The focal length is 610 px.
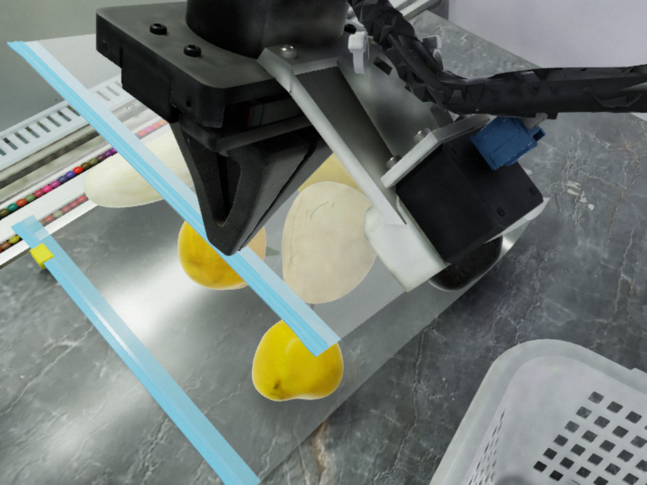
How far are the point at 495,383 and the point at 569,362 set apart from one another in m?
0.048

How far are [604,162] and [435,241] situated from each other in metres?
0.481

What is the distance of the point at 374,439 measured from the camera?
39.9 cm

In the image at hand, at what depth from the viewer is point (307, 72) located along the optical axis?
191mm

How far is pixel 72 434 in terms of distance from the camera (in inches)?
15.10

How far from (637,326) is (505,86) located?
15.48 inches

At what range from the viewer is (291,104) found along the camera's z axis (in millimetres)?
207

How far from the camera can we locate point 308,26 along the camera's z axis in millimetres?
199

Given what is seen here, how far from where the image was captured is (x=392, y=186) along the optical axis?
0.192 metres

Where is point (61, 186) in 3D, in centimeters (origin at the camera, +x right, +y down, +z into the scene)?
(-22.4, -4.8, 51.7)

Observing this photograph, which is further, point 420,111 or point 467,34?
point 467,34

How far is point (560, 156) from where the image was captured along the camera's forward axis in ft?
1.951

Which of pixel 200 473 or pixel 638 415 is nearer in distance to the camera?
pixel 200 473

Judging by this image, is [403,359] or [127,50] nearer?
[127,50]

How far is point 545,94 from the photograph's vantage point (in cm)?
14.8

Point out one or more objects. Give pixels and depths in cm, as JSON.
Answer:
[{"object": "white plastic basket", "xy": [560, 373], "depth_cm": 33.1}]

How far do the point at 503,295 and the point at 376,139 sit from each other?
0.320m

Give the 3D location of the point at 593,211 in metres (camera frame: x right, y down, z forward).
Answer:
(0.245, -0.028, 0.550)
